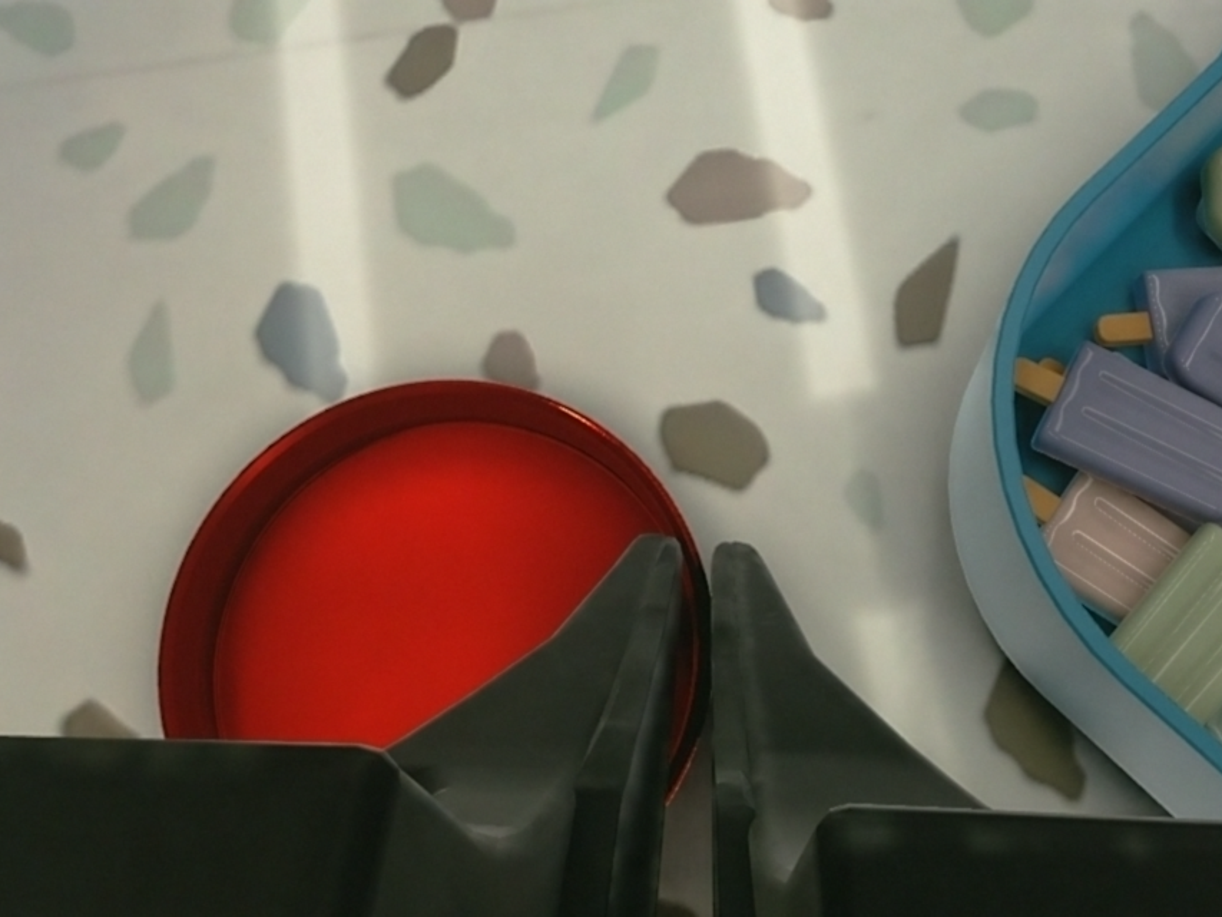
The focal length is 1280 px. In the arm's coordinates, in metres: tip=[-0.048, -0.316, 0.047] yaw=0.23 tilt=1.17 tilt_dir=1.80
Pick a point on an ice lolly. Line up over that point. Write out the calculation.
Ice lolly: pixel (1175, 442)
Going straight down, the gripper lands at: (698, 563)
Offset right in the picture ≈ 0.061 m
Offset up in the picture ≈ 0.014 m
Picture right, in the arm's axes = (cos(yaw), sin(yaw)) = (cos(0.23), sin(0.23)) = (0.974, 0.228)
Picture up, in the arm's axes = (-sin(yaw), cos(yaw)) = (-0.228, 0.974)
Move = offset right * picture right + offset up * picture up = 0.061 * (0.974, 0.228) + 0.014 * (-0.228, 0.974) = (0.056, 0.028) m
Target = tip + move = (-0.048, -0.316) + (0.056, 0.028) = (0.008, -0.288) m
Length of the move = sqrt(0.056^2 + 0.028^2) = 0.063 m
Lined up to begin with (within 0.02 m)? 0.063 >= 0.02, so no
